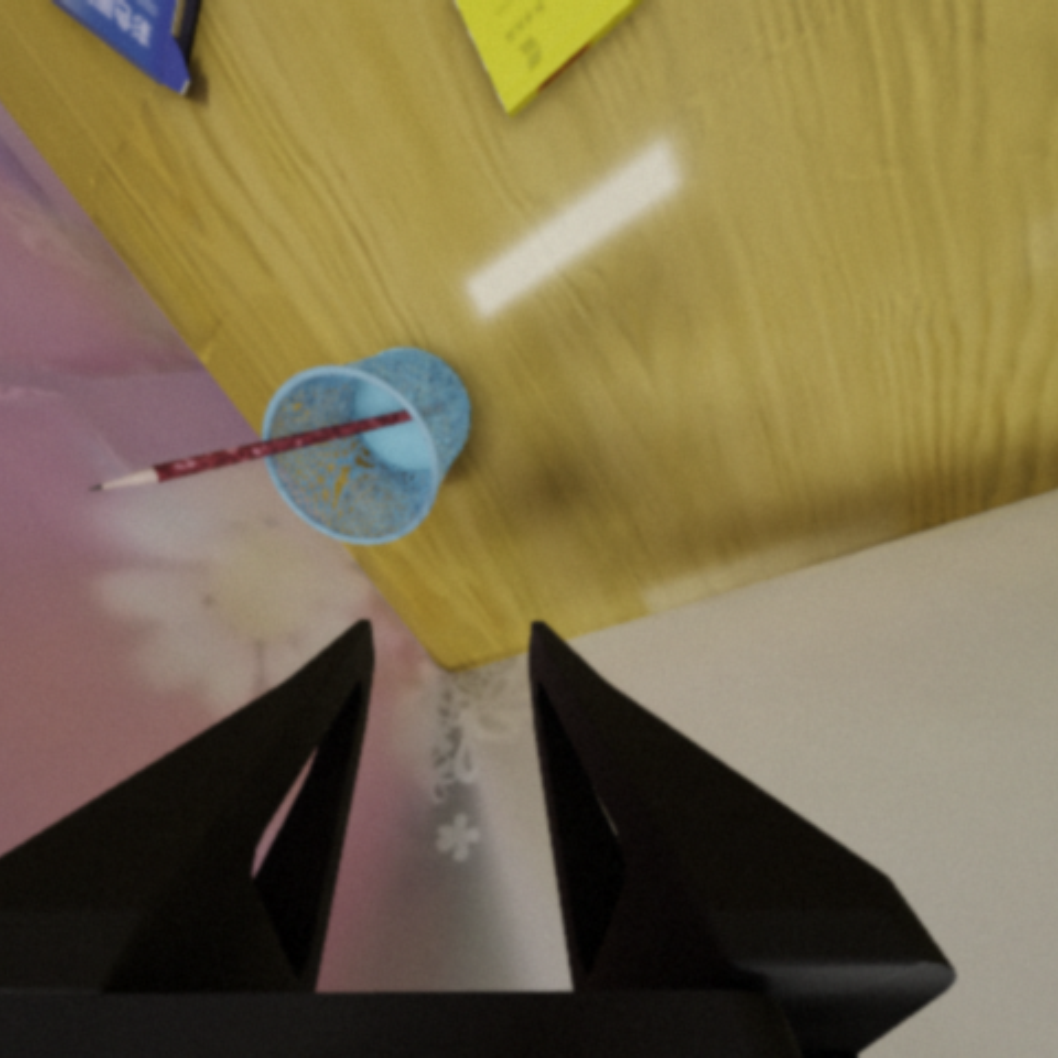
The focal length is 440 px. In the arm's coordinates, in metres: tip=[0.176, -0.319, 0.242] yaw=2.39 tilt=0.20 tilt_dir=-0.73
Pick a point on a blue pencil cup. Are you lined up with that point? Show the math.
Blue pencil cup: at (406, 446)
Where the gripper would land: (521, 426)
Offset right in the image ≈ -0.078 m
Offset up in the image ≈ -0.019 m
Image right, in the arm's axes = (cos(yaw), sin(yaw)) = (cos(2.39), sin(2.39)) = (-0.731, 0.683)
Image up, in the arm's axes = (-sin(yaw), cos(yaw)) = (-0.683, -0.731)
Move = offset right × image right + offset up × image up = -0.078 × (-0.731, 0.683) + (-0.019) × (-0.683, -0.731) = (0.070, -0.039) m
New position = tip + move = (0.176, -0.319) + (0.070, -0.039) = (0.246, -0.358) m
Length of the move = √(0.070² + (-0.039)²) = 0.080 m
Lined up (within 0.02 m)? 0.080 ≥ 0.02, so no
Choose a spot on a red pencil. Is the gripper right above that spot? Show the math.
Red pencil: at (166, 472)
Where the gripper would land: (521, 426)
Offset right in the image ≈ -0.134 m
Offset up in the image ≈ 0.012 m, after correcting for the viewing angle (in raw pixels, the point is below the landing spot)
Image right, in the arm's axes = (cos(yaw), sin(yaw)) = (cos(2.39), sin(2.39)) = (-0.731, 0.683)
Image up, in the arm's axes = (-sin(yaw), cos(yaw)) = (-0.683, -0.731)
Move = offset right × image right + offset up × image up = -0.134 × (-0.731, 0.683) + 0.012 × (-0.683, -0.731) = (0.090, -0.100) m
New position = tip + move = (0.176, -0.319) + (0.090, -0.100) = (0.266, -0.419) m
Length of the move = √(0.090² + (-0.100)²) = 0.135 m
Lined up (within 0.02 m)? 0.135 ≥ 0.02, so no
